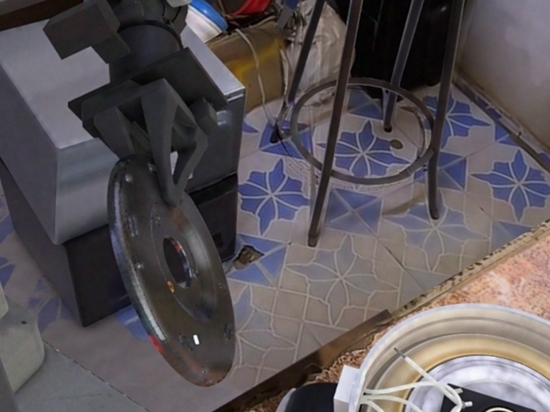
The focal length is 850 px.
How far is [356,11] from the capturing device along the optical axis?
166.5 cm

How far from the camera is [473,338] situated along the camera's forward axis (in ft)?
1.658

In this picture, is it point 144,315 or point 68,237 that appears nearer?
point 144,315

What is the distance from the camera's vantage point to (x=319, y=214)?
6.658ft

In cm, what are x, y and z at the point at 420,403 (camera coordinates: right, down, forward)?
(8.0, 10.9, 47.0)

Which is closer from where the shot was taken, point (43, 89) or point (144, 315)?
point (144, 315)

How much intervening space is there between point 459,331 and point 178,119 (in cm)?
25.1

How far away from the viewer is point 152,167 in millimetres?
579

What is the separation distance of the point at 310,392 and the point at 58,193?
3.756ft

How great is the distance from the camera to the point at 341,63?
175.4cm

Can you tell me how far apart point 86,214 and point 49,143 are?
0.615 ft

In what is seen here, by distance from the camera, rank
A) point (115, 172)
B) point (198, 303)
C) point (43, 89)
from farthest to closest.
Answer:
point (43, 89), point (198, 303), point (115, 172)

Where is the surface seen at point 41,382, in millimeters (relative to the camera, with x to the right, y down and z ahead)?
(-416, 314, 1507)

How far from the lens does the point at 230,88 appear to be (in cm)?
161.4

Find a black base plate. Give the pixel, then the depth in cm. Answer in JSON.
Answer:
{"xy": [191, 322], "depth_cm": 54.1}

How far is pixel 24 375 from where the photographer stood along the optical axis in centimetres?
149.3

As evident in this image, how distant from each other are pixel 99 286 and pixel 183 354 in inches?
51.92

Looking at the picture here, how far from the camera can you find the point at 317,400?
0.487m
